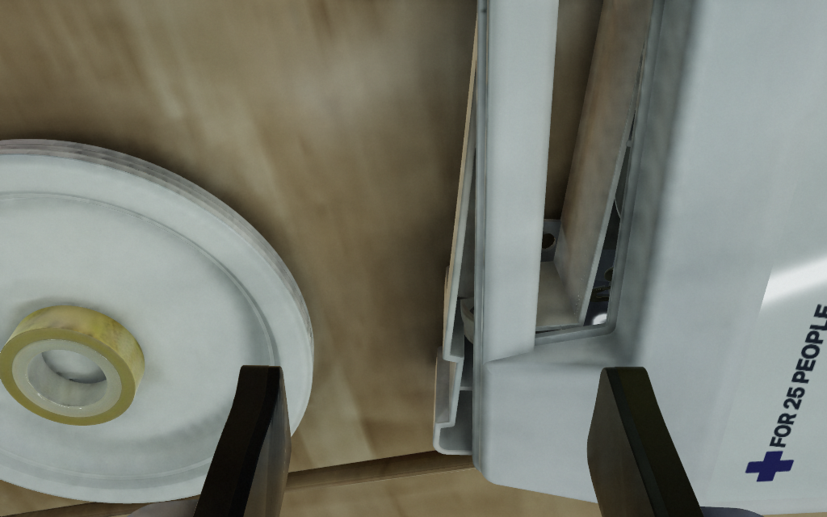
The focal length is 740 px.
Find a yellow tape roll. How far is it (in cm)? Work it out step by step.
Pixel: (56, 325)
Edge pixels: (8, 339), (136, 391)
Span in pixels = √((136 - 8)² + (391 - 339)²) = 138 px
Actual span ≈ 4.4 cm
Distance = focal length × actual span / span in pixels = 740 × 4.4 / 138 = 23.6 cm
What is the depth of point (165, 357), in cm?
26.7
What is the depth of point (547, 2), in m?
0.16
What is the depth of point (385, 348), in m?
0.28
